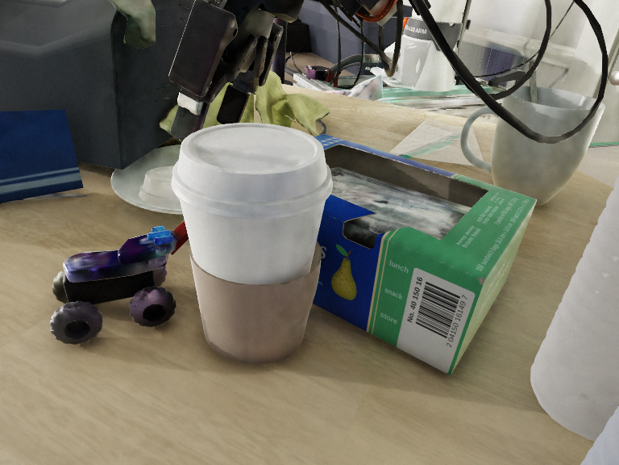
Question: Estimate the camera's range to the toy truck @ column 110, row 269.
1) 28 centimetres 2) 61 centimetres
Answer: 1

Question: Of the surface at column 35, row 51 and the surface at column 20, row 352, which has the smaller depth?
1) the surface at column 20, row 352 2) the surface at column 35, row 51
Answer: 1

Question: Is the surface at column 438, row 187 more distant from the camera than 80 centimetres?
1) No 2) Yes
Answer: 1

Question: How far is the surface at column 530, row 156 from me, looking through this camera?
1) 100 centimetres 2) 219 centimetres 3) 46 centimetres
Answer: 3

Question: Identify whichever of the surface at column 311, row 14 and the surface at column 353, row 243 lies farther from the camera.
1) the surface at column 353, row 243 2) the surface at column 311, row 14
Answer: 2

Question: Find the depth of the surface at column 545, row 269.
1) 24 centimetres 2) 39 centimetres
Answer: 2

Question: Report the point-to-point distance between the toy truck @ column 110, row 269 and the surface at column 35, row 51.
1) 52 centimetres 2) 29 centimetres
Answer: 2

